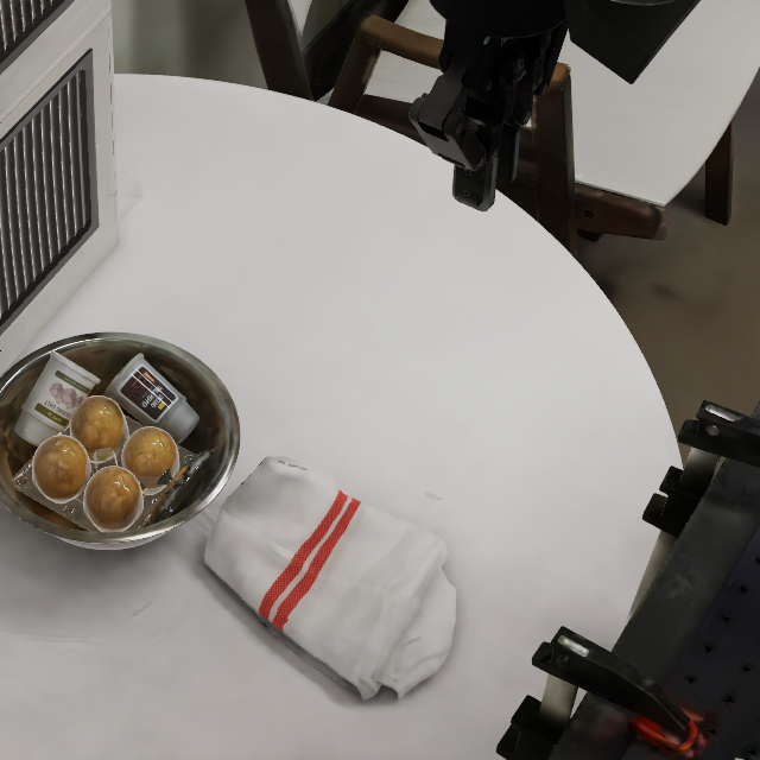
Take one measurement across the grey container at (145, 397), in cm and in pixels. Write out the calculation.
Real size ~ 7.3 cm
Edge pixels: (119, 371), (185, 438)
Size in pixels = sqrt((185 - 119)**2 + (438 - 371)**2) = 94 px
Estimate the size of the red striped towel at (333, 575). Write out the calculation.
Real size ~ 20.5 cm
Edge pixels: (221, 507), (449, 647)
Size in pixels = sqrt((449 - 221)**2 + (647 - 507)**2) = 268 px
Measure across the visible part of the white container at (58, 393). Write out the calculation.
Real size ~ 7.1 cm
Edge pixels: (29, 442), (76, 364)
Size in pixels = sqrt((76 - 29)**2 + (442 - 364)**2) = 91 px
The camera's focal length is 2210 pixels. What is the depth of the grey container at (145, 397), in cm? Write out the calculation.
Distance = focal length * real size / size in pixels = 2210 * 7.3 / 94 = 171.6 cm
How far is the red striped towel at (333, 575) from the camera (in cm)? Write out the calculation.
Distance = focal length * real size / size in pixels = 2210 * 20.5 / 268 = 169.0 cm
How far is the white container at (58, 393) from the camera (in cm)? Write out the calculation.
Distance = focal length * real size / size in pixels = 2210 * 7.1 / 91 = 172.4 cm
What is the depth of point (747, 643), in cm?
133.2
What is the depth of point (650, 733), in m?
1.281
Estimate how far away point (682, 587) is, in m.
1.367
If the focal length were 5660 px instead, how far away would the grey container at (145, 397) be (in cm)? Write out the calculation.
Distance = focal length * real size / size in pixels = 5660 * 7.3 / 94 = 439.6 cm
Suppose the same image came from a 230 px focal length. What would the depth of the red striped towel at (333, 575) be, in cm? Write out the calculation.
Distance = focal length * real size / size in pixels = 230 * 20.5 / 268 = 17.6 cm
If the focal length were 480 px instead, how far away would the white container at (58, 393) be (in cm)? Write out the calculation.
Distance = focal length * real size / size in pixels = 480 * 7.1 / 91 = 37.5 cm
